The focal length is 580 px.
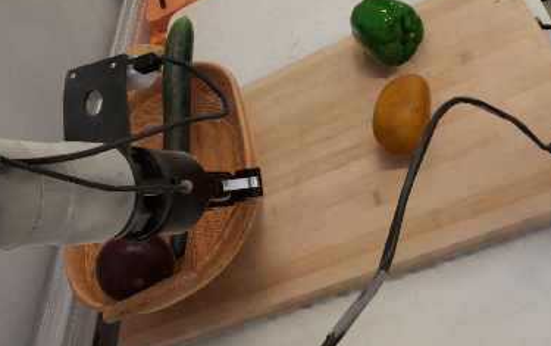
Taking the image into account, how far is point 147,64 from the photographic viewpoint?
438 millimetres

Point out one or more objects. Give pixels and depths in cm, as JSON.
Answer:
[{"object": "green bell pepper", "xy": [388, 19], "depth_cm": 67.4}, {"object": "yellow-brown potato", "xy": [394, 136], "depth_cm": 60.5}]

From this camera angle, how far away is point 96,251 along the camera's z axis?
754mm

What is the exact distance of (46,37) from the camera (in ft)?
3.638

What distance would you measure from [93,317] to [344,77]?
0.533 meters

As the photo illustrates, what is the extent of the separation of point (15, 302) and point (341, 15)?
0.638 m

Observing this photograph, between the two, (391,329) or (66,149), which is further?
(391,329)

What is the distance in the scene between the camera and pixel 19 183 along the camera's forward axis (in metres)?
0.350

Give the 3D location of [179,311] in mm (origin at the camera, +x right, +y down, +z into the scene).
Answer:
(-110, 159, 681)

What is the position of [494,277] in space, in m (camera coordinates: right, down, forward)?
(0.202, 0.096, 0.536)

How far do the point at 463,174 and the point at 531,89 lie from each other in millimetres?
119

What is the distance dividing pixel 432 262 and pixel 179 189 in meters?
0.278

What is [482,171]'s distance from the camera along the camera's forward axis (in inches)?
22.71

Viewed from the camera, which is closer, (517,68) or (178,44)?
(517,68)

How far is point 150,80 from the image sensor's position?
459 mm

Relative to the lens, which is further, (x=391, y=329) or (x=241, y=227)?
(x=241, y=227)

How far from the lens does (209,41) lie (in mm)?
1018

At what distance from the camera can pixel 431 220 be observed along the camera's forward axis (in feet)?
1.894
